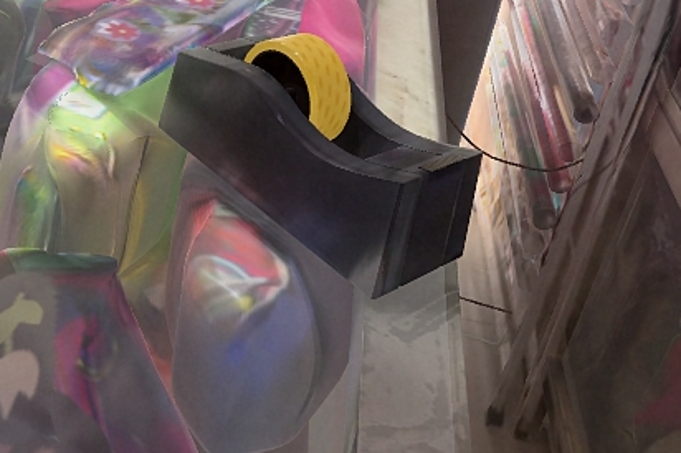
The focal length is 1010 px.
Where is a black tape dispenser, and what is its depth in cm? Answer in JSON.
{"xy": [385, 237], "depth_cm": 38.2}
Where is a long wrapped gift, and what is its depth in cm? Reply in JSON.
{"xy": [121, 37], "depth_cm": 52.5}
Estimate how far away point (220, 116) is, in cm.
44.1
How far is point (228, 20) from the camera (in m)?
0.584
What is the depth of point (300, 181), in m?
0.412
